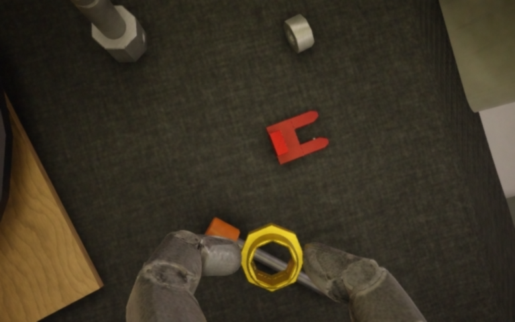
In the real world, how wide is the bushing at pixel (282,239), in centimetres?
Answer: It's about 2.6 centimetres across.
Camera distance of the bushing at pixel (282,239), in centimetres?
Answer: Close to 16.9 centimetres.
